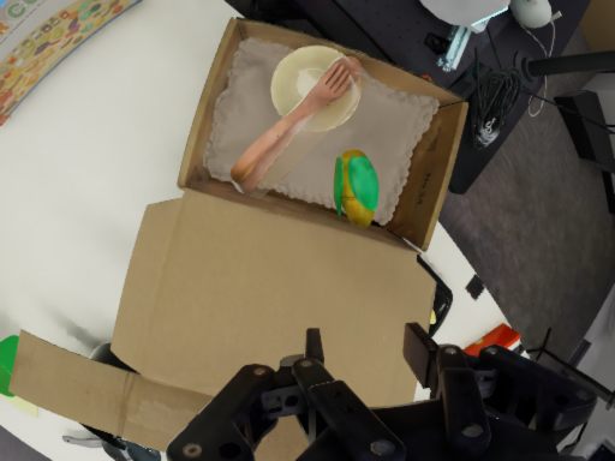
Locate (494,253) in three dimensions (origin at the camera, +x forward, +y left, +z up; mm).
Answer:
(1524, -1061, -133)

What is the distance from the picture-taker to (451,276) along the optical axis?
18.71 inches

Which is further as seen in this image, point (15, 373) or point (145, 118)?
point (145, 118)

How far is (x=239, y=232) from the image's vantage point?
0.808ft

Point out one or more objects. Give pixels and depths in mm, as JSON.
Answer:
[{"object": "toy corn cob", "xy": [356, 195], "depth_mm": 297}, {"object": "reddish-brown utensils", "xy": [335, 100], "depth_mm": 249}]

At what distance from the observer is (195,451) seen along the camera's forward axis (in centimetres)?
6.1

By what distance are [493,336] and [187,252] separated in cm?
59.9

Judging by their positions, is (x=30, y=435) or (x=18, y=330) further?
(x=30, y=435)

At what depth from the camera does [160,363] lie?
210mm

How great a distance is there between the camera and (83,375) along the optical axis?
0.184m

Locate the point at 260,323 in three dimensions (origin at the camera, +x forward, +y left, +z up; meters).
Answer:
(0.236, 0.038, -0.074)

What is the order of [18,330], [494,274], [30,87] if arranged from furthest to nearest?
1. [494,274]
2. [18,330]
3. [30,87]

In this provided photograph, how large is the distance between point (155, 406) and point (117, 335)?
6.5 centimetres

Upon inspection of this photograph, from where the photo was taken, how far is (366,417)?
73 mm

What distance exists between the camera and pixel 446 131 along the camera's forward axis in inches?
10.87

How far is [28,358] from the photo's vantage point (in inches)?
6.52

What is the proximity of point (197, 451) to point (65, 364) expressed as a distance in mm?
212

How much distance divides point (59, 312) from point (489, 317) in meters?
0.758
